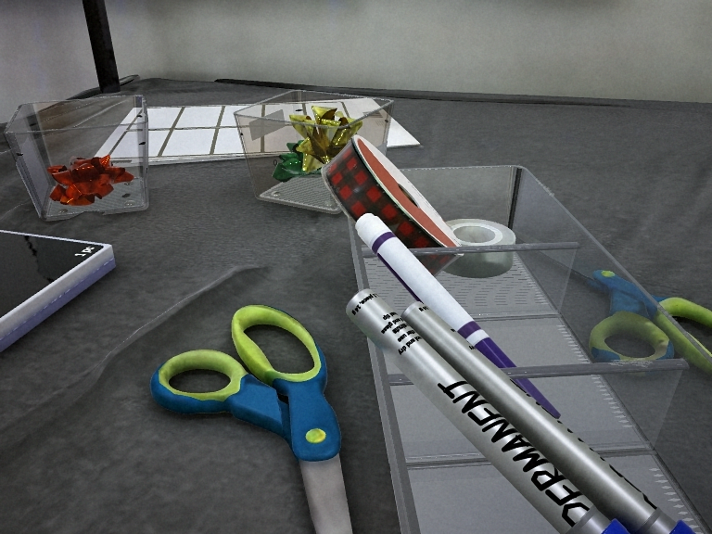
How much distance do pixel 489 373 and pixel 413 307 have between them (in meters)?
0.040

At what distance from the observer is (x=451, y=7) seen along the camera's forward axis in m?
0.873

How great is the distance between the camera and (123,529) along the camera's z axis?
0.245 meters

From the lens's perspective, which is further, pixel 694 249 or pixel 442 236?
pixel 694 249

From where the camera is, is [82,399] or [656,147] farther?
[656,147]

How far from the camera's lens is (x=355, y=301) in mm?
256

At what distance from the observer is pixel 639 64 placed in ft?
2.800

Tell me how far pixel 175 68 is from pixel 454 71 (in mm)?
420

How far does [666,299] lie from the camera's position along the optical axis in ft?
1.243

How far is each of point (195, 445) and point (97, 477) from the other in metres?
0.041

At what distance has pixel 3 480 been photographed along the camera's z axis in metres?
0.273

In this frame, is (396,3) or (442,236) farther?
(396,3)

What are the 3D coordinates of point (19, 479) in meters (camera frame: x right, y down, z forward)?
(-0.140, 0.088, 0.273)

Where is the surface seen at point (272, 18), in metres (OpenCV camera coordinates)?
(-0.119, -0.353, 0.931)

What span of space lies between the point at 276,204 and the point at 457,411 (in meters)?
0.346

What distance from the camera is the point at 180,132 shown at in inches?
28.61

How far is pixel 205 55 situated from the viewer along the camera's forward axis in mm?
976

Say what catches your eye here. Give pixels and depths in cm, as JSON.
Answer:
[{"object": "white marker", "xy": [371, 228], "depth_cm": 34.1}, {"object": "clear bin", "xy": [53, 162], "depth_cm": 48.3}, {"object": "silver marker", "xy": [530, 472], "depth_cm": 21.6}]
